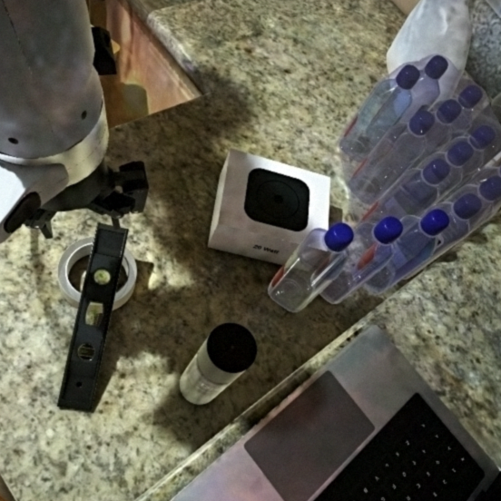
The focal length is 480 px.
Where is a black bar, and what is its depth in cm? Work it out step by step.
Pixel: (111, 252)
Edge pixels: (77, 314), (109, 320)
Span in pixels = √((109 − 77)² + (320 − 314)²) = 33 px
Physical span ≈ 3.9 cm
Depth = focal length × physical span ÷ span in pixels = 480 × 3.9 ÷ 33 = 56.7 cm
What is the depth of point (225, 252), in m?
0.711
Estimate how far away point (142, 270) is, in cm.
66.2
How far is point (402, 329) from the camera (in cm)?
59.9
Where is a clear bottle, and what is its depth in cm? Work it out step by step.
Pixel: (311, 279)
Edge pixels: (289, 256), (326, 286)
Span in pixels = √((326 − 289)² + (286 − 256)²) = 48 px
Physical span ≈ 6.2 cm
Depth = focal length × physical span ÷ span in pixels = 480 × 6.2 ÷ 48 = 62.0 cm
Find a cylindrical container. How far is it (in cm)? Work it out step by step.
Pixel: (193, 388)
Edge pixels: (186, 368), (216, 395)
Span in pixels = √((216 − 186)² + (395 − 368)²) = 40 px
Physical span ≈ 4.8 cm
Depth = focal length × physical span ÷ span in pixels = 480 × 4.8 ÷ 40 = 57.6 cm
